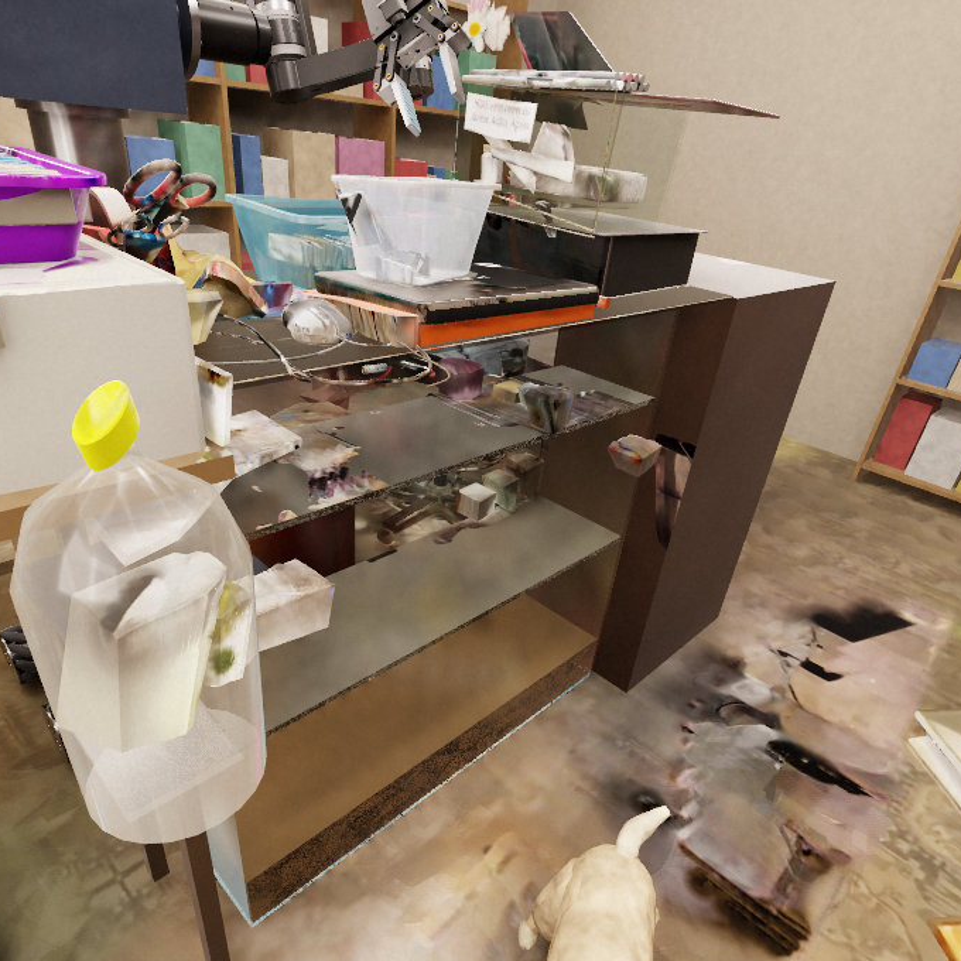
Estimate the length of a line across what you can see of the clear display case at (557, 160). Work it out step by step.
Actual size ≈ 36.9 cm
Edge pixels: (455, 151), (673, 171)
Apparent size = √((673 - 455)² + (171 - 151)²) = 219 px
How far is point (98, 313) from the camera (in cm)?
52.8
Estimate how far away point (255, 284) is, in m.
0.84
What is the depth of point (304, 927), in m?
1.24
